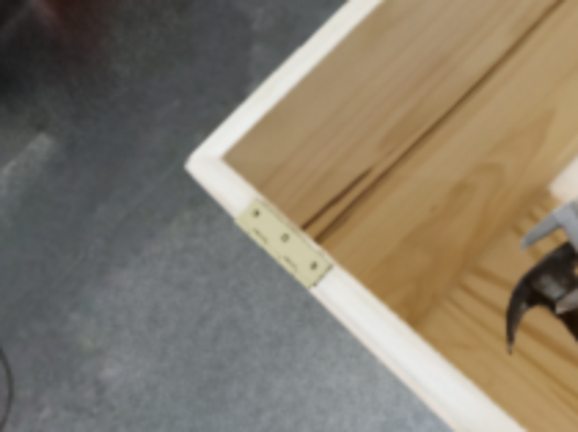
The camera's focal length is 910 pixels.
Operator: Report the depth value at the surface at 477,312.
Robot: Approximately 0.77 meters.
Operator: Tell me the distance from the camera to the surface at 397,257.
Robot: Maybe 0.71 meters.
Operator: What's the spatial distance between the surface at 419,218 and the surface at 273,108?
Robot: About 0.20 meters, straight-line.
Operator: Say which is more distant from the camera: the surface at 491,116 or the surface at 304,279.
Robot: the surface at 491,116
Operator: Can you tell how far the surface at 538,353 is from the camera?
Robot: Close to 0.73 meters.
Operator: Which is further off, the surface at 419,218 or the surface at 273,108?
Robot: My answer is the surface at 419,218.
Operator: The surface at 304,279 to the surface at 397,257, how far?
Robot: Somewhere around 0.25 meters.
